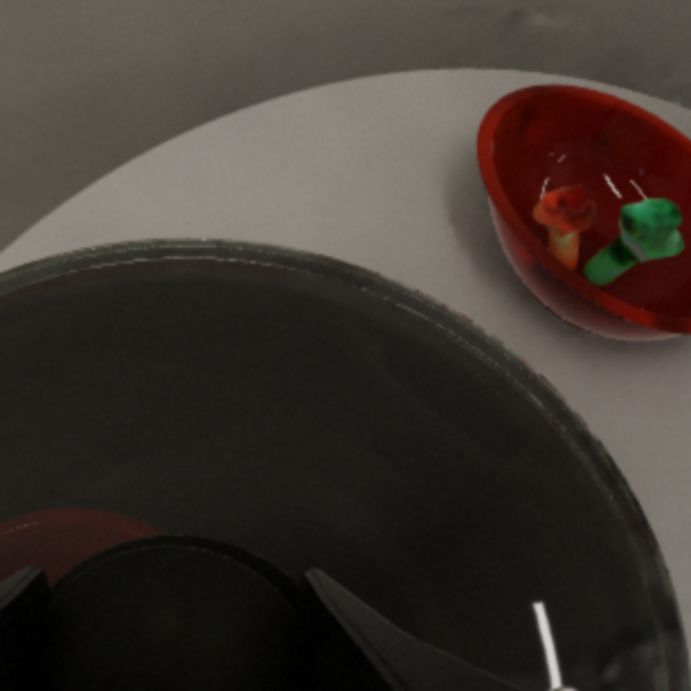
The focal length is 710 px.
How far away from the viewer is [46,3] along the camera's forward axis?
0.52 m

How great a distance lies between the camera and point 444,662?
0.07 metres

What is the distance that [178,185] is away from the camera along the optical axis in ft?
1.18

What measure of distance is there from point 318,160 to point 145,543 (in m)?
0.30

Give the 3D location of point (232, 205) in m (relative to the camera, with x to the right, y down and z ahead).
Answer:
(-0.057, -0.072, 0.358)

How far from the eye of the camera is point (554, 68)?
0.72 meters

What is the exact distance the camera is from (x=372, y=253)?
35.5 cm

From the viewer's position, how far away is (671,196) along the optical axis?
1.248 feet

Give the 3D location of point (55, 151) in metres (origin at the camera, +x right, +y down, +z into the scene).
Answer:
(-0.289, -0.201, 0.657)

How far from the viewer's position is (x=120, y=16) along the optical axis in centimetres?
55.0

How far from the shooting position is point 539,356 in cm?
33.9

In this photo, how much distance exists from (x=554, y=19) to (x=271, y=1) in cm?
29.7

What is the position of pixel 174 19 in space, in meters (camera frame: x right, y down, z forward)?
(-0.141, -0.292, 0.569)

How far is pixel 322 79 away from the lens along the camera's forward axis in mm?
673
